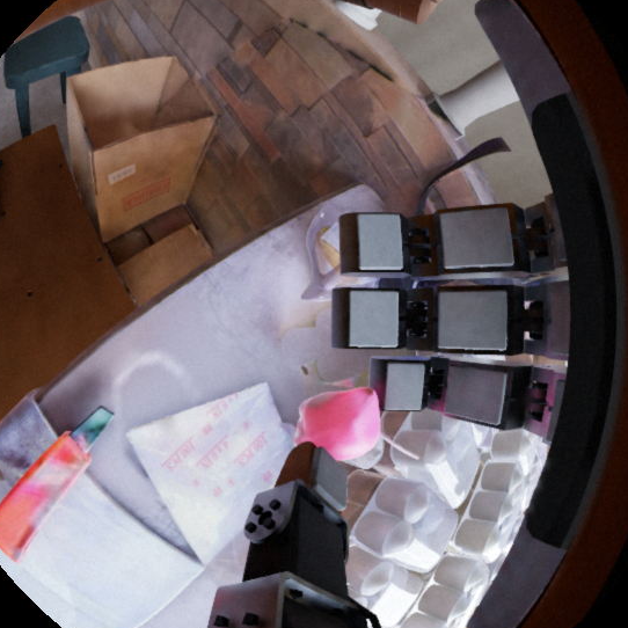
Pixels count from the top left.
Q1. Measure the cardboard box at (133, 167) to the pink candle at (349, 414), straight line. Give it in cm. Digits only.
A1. 55.3

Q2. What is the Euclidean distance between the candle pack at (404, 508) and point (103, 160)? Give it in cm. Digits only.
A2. 59.9

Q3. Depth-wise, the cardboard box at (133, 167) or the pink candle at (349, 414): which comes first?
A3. pink candle

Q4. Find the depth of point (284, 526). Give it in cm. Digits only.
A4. 6.9

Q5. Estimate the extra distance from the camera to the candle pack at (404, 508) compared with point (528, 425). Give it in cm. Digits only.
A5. 7.9

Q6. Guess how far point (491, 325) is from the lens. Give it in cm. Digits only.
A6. 10.4

